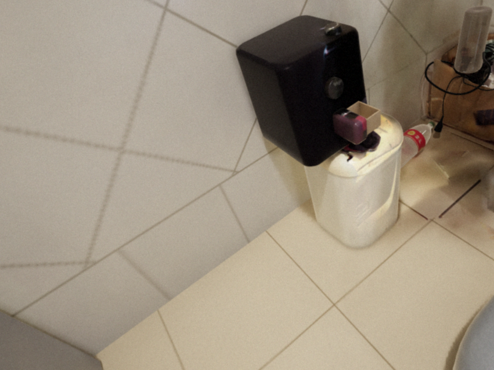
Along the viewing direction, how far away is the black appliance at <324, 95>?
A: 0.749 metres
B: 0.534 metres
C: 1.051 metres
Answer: A: 0.749 metres
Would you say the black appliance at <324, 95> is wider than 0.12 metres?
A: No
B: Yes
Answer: B: Yes
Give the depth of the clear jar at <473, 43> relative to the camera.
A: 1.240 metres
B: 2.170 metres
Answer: A: 1.240 metres
